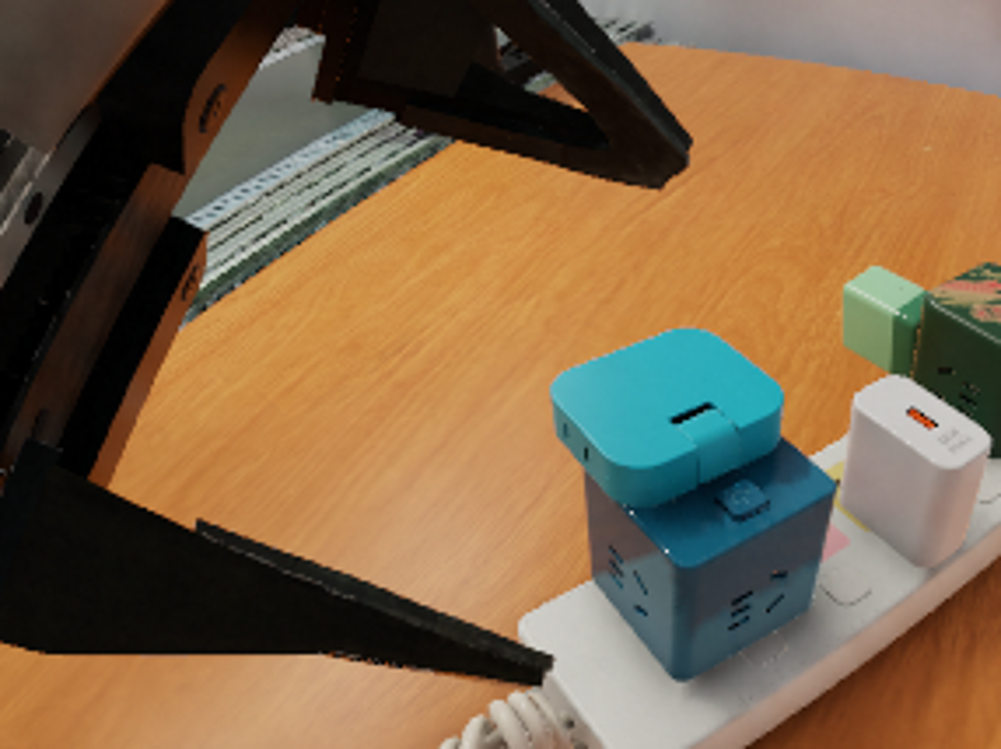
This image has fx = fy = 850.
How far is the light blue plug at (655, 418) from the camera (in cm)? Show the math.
True size ≈ 6.7 cm
Edges: (574, 454), (762, 371)
Apparent size = sqrt((762 - 574)^2 + (454 - 371)^2) = 206 px
Distance = focal length * true size / apparent size = 850 * 6.7 / 206 = 27.6 cm
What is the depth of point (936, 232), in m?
0.529
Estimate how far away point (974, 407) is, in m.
0.319
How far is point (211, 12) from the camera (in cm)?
9.6
